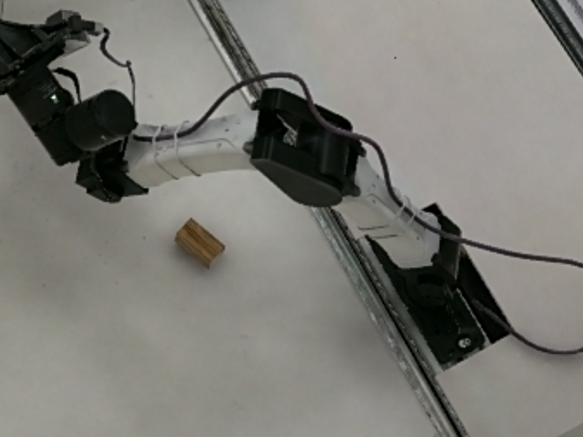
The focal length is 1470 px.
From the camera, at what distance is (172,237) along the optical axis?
1904mm

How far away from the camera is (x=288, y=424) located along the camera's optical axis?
183.5cm

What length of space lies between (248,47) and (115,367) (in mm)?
499

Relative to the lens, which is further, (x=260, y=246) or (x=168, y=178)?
(x=260, y=246)

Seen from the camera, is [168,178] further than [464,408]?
No

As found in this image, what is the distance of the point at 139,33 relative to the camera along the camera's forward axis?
79.33 inches

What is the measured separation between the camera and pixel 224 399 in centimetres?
183.1

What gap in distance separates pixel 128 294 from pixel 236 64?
0.385 m

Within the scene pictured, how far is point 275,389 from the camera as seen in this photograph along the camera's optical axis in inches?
72.83

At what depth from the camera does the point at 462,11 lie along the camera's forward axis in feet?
6.992

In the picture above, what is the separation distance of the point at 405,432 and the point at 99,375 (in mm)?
392

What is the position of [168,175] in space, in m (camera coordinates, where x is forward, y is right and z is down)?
(1.685, -0.141, -0.050)

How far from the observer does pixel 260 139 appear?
1586 mm

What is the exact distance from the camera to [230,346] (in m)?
1.861

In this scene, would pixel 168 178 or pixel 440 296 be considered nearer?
pixel 168 178

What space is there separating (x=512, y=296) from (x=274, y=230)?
12.94 inches

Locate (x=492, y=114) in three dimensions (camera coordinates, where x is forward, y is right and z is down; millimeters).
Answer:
(2070, 280, -145)

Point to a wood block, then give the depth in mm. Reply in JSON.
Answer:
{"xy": [189, 234], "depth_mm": 1879}
